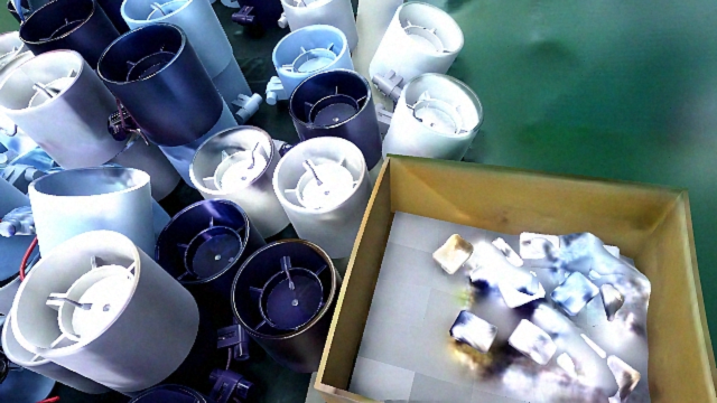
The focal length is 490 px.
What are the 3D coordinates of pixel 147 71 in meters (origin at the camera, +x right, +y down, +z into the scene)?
(-0.137, -0.085, 0.318)

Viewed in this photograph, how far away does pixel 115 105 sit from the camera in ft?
1.062

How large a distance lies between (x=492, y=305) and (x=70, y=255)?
0.218 metres

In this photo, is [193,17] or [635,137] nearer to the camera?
[193,17]

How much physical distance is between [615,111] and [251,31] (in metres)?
0.332

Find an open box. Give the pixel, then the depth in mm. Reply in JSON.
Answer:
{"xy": [439, 188], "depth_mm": 291}

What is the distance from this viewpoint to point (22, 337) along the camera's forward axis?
0.635 ft

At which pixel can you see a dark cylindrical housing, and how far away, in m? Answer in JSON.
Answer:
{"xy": [170, 100], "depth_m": 0.293}

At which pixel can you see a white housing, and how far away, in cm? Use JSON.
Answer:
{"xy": [429, 26], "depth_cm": 38.9}

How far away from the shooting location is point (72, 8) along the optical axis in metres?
0.359

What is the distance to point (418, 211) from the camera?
315mm

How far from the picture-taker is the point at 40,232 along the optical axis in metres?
0.245

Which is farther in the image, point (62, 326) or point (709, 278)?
point (709, 278)

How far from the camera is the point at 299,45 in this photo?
38.0cm

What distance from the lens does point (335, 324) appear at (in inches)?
8.98

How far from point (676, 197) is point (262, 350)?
241 mm

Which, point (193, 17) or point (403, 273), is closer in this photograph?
point (403, 273)

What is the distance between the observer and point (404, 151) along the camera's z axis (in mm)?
325

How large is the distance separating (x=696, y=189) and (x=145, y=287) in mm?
331

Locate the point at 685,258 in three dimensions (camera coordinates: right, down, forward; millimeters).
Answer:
(155, 27, 232)
